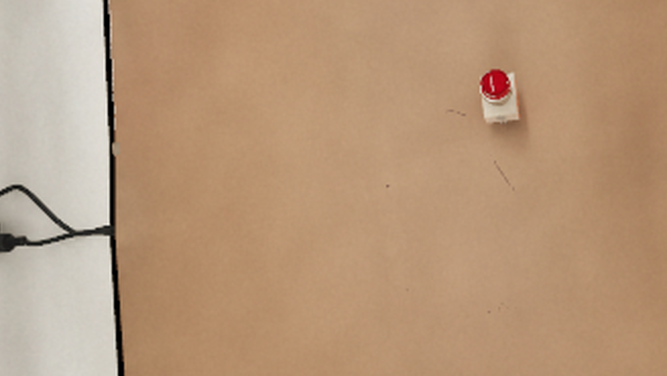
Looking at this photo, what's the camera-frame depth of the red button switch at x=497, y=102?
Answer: 0.503 meters
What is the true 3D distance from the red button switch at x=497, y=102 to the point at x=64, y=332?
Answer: 0.520 meters
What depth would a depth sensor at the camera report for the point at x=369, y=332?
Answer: 0.588 meters
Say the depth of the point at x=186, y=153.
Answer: 0.676 meters
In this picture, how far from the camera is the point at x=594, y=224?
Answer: 0.523 meters
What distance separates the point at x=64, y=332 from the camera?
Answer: 0.708 meters
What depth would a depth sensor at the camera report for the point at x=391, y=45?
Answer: 0.609 meters
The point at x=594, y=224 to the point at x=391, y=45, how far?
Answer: 0.264 meters
